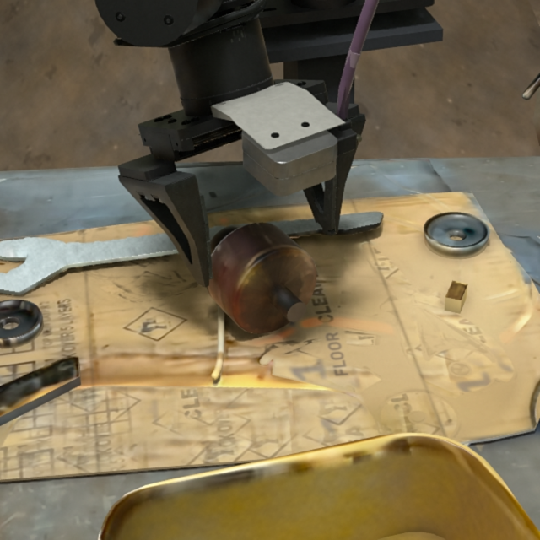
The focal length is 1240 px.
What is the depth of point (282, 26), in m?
1.151
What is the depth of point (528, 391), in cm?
74.2
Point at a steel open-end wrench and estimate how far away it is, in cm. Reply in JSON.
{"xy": [60, 258], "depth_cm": 85.3}
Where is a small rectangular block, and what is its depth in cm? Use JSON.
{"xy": [451, 302], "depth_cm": 80.3}
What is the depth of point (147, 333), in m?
0.797
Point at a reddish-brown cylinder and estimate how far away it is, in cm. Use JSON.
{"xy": [264, 280], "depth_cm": 76.6}
